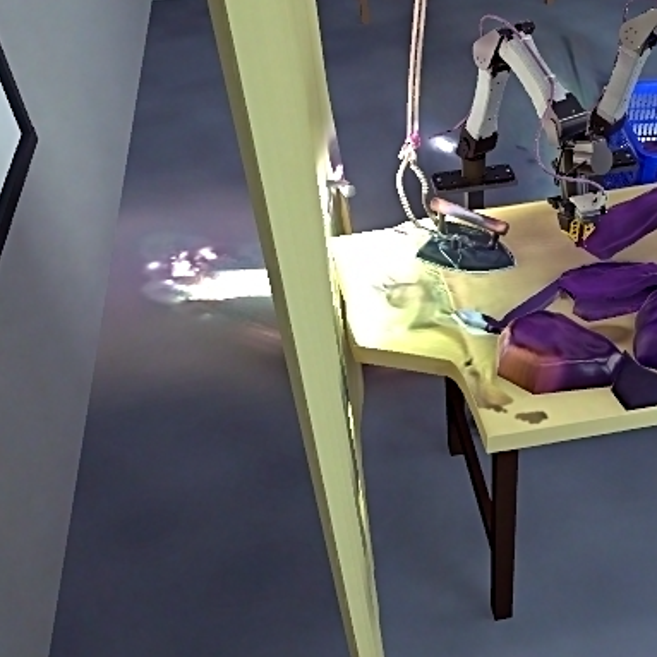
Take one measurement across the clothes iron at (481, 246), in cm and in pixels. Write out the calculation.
Actual size ≈ 22.1 cm
Edge pixels: (422, 227), (514, 257)
Apparent size = √((514 - 422)² + (257 - 227)²) = 97 px
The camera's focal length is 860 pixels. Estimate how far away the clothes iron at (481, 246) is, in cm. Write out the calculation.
Depth = focal length × actual size / apparent size = 860 × 22.1 / 97 = 195.9 cm
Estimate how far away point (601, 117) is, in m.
2.08
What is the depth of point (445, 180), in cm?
214.7
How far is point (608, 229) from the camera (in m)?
1.85
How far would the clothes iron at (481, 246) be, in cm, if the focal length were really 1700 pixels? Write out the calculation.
Depth = focal length × actual size / apparent size = 1700 × 22.1 / 97 = 387.3 cm
